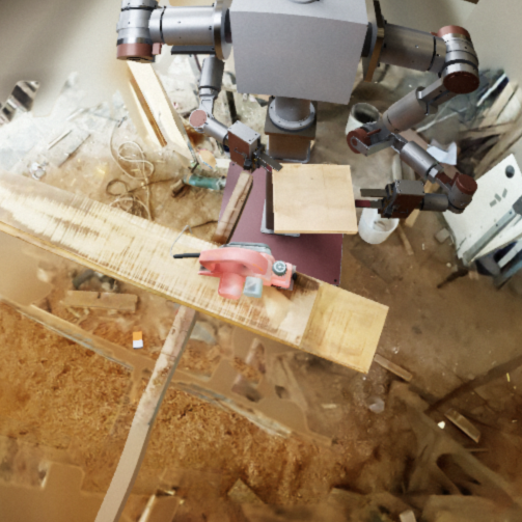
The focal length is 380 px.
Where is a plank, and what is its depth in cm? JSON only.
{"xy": [330, 335], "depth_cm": 105.2}
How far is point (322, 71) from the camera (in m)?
0.76
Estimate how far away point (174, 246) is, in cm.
112.7
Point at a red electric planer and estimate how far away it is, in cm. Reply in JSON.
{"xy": [228, 265], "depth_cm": 102.9}
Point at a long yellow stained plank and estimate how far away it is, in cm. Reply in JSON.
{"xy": [66, 214], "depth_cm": 118.3}
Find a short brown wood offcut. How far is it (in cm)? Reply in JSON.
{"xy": [100, 298], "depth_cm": 197.6}
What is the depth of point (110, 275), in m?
1.14
